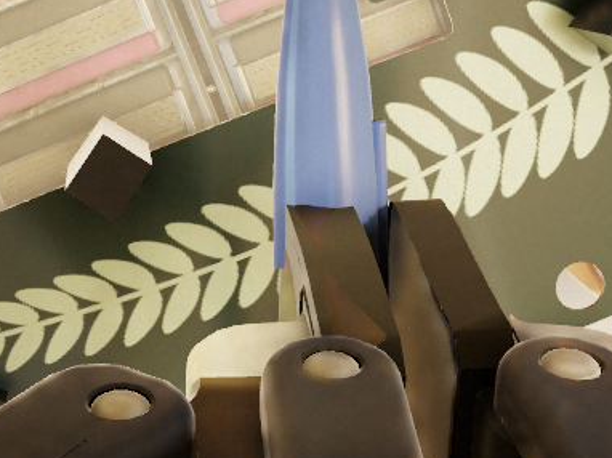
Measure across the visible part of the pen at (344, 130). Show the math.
Real size ~ 1.2 cm
Edges: (275, 132), (385, 130)
Apparent size = sqrt((385 - 275)**2 + (132 - 130)**2) = 110 px
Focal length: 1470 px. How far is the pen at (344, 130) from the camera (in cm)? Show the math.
Distance from the camera = focal length * real size / apparent size = 1470 * 1.2 / 110 = 16.0 cm
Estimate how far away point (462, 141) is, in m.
0.252
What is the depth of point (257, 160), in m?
0.251
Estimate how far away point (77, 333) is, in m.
0.258
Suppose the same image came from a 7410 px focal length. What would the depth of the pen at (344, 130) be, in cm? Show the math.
Distance from the camera = focal length * real size / apparent size = 7410 * 1.2 / 110 = 80.8 cm
